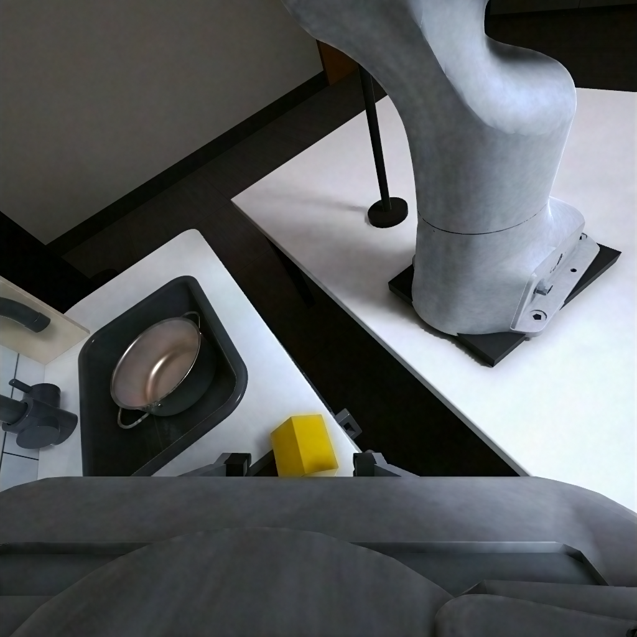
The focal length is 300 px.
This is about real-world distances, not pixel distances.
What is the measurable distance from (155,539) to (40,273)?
5.937 feet

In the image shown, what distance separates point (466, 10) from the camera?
15.7 cm

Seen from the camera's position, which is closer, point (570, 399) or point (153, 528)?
point (153, 528)

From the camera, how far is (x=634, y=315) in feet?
1.07

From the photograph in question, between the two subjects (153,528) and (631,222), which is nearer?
(153,528)

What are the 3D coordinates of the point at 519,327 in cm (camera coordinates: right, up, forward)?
(22.0, -1.0, 33.3)

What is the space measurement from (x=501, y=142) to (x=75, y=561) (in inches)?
10.88

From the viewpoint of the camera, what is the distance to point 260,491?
100mm

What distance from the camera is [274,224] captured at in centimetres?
64.7

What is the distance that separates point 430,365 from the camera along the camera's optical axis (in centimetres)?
36.3

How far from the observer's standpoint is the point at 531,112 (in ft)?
0.61

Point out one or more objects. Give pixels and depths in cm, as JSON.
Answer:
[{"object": "yellow block", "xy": [312, 445], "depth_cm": 20.4}, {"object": "pot", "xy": [145, 371], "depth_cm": 40.8}, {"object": "faucet", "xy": [39, 321], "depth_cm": 34.5}, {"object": "tap lever", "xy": [42, 386], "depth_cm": 32.8}]

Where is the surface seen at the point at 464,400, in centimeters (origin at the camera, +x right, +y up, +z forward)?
(15.8, -8.8, 32.9)

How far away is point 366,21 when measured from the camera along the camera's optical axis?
167mm

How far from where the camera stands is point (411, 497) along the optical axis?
9.7cm

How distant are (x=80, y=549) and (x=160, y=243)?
1.90 metres

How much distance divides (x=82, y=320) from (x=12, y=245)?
4.345 ft

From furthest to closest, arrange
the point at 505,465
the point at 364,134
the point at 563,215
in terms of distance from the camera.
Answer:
the point at 364,134, the point at 505,465, the point at 563,215
